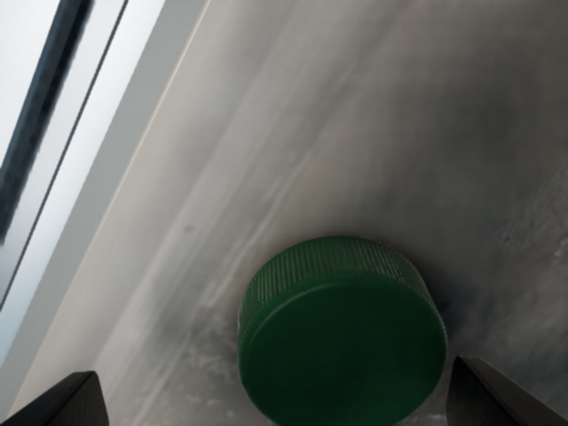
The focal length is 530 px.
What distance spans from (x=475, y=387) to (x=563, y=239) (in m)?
0.038

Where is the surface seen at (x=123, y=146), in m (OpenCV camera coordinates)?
(-0.030, -0.012, 0.098)

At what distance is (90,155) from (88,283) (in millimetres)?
28

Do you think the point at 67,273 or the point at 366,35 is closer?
the point at 366,35

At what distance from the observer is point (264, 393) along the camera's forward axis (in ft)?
0.327

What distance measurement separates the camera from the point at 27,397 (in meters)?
0.125

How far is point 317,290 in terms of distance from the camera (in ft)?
0.296

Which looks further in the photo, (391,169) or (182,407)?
(182,407)

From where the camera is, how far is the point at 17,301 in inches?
4.54

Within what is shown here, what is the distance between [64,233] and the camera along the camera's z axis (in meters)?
0.107

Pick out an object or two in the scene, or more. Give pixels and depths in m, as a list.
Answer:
- green bottle cap [311, 318]: 0.093 m

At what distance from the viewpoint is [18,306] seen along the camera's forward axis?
11.6cm

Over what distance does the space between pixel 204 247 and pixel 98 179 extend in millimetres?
24

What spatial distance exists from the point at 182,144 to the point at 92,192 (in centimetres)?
2.2

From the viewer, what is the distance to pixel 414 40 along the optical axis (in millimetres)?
86

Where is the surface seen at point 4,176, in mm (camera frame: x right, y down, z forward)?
(-54, -7, 103)

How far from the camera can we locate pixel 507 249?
0.343 ft
